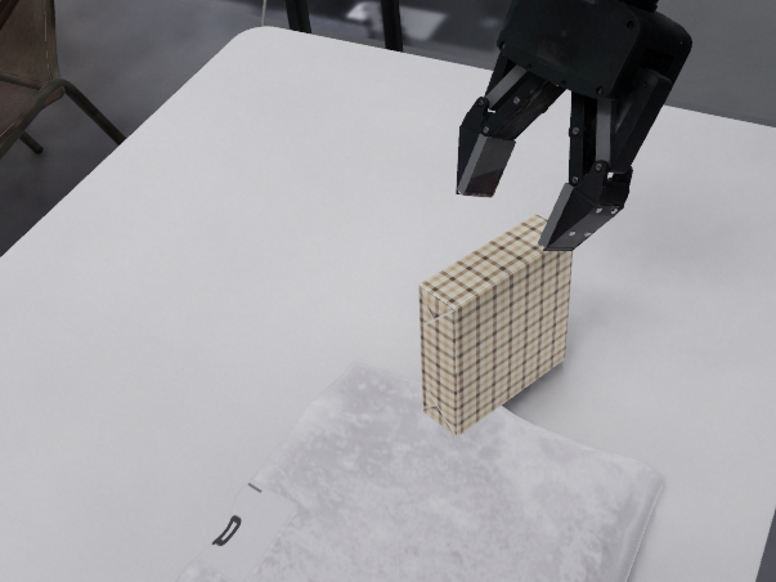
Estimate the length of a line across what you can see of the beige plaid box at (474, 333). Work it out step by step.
Real span ~ 11.4 cm
Edge pixels: (420, 373), (572, 263)
Apparent span = sqrt((572 - 420)**2 + (373 - 263)**2) = 188 px
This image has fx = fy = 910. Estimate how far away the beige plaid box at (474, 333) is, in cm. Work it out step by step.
Depth = focal length * real span / apparent span = 910 * 11.4 / 188 = 55.2 cm
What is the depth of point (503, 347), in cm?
54.5
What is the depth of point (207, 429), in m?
0.607
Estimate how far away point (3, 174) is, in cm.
213.2
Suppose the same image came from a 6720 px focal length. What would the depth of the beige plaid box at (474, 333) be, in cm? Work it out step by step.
Depth = focal length * real span / apparent span = 6720 * 11.4 / 188 = 407.5 cm
